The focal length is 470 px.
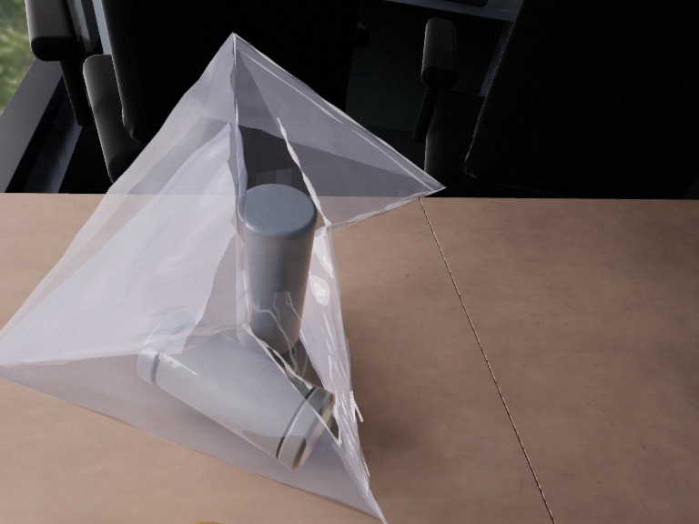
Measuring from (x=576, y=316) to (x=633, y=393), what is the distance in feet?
0.244

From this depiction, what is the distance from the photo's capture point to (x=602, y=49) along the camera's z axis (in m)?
0.697

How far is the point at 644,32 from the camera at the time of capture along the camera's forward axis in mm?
674

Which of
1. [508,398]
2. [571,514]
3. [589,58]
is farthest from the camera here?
[589,58]

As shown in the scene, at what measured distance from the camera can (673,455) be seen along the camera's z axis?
327 mm

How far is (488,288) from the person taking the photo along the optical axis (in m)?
0.413

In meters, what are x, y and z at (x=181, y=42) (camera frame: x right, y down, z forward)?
(-0.249, -0.326, 0.700)

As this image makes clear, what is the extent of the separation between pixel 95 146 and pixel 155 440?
1.303m

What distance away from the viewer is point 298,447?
0.251 m

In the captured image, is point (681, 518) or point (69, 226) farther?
point (69, 226)

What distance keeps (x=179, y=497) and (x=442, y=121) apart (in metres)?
1.078

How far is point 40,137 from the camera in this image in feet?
3.747

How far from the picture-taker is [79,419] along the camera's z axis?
283mm

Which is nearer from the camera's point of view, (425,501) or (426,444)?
(425,501)

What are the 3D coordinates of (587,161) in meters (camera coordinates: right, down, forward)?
(0.416, -0.176, 0.825)

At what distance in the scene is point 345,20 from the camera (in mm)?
791

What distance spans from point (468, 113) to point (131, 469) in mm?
1157

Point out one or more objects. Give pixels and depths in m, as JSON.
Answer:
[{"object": "clear plastic bag", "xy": [150, 340], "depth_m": 0.189}, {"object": "grey cylinder", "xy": [285, 449], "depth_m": 0.254}]
